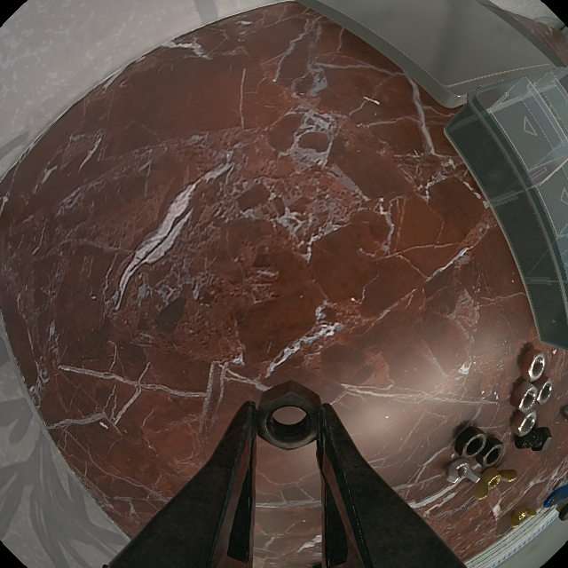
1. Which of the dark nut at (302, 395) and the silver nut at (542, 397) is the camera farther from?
Looks like the silver nut.
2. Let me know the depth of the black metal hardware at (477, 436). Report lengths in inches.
About 5.4 inches from the camera.
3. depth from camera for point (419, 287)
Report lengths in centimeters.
Estimated at 15.1 centimeters.
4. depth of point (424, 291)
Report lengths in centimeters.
15.0 centimeters, roughly.
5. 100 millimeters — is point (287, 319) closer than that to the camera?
nope
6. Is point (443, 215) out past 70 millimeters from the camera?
yep
